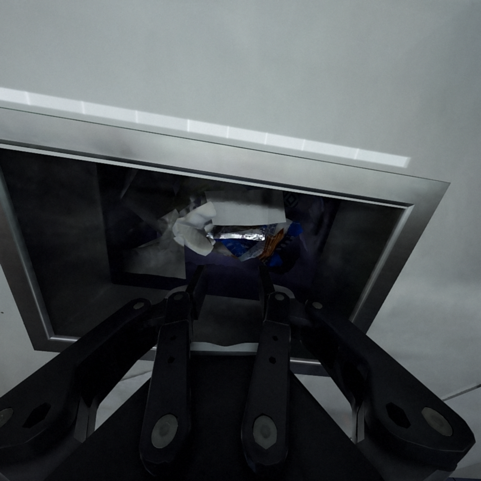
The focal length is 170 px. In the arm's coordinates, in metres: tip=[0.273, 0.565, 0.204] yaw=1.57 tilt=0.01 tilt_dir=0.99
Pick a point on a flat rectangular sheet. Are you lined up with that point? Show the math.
Flat rectangular sheet: at (263, 208)
Where the gripper would land: (236, 223)
Gap right in the picture: about 0.042 m
Gap up in the picture: about 0.032 m
Picture right, in the arm's axes = (cos(yaw), sin(yaw)) = (cos(1.57), sin(1.57)) = (0.001, 1.000)
Picture up, in the arm's axes = (-sin(yaw), cos(yaw)) = (-1.000, 0.001)
Move = gap right * picture right + gap up * picture up = 0.042 * (0.001, 1.000) + 0.032 * (-1.000, 0.001) = (-0.032, 0.042) m
New position = tip + move = (0.273, 0.565) + (-0.032, 0.042) = (0.241, 0.607) m
Length of the move = sqrt((-0.032)^2 + 0.042^2) = 0.053 m
Lined up (within 0.02 m)? 0.053 >= 0.02, so no
